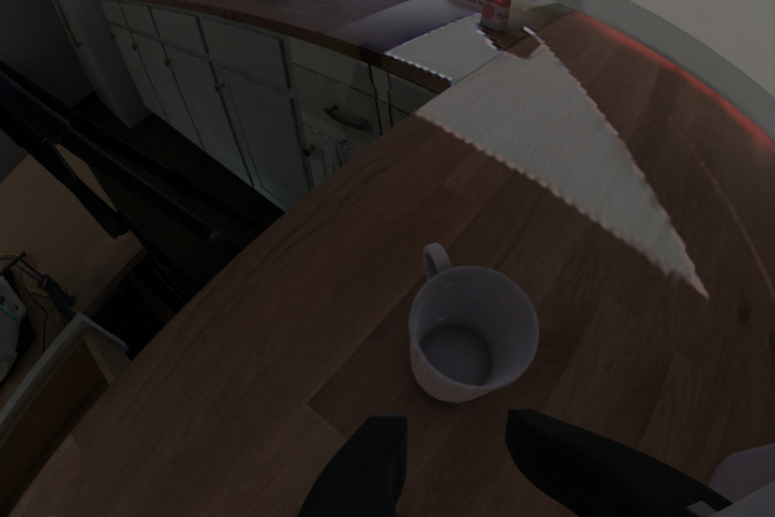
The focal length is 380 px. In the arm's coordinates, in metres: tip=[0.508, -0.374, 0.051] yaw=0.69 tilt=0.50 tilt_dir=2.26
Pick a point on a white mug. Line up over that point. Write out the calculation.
White mug: at (464, 320)
Where the gripper would land: (418, 448)
Offset right in the picture ≈ 0.038 m
Offset up in the picture ≈ 0.098 m
Picture right, in the arm's axes = (cos(yaw), sin(yaw)) = (cos(0.69), sin(0.69)) = (0.771, 0.637)
Picture up, in the arm's axes = (-sin(yaw), cos(yaw)) = (-0.637, 0.771)
Move = offset right · picture right + offset up · picture up = 0.038 · (0.771, 0.637) + 0.098 · (-0.637, 0.771) = (-0.033, 0.100) m
New position = tip + move = (0.508, -0.374) + (-0.033, 0.100) = (0.475, -0.274) m
Distance to move = √((-0.033)² + 0.100²) = 0.105 m
Lined up before moving (within 0.02 m)? 0.105 ≥ 0.02, so no
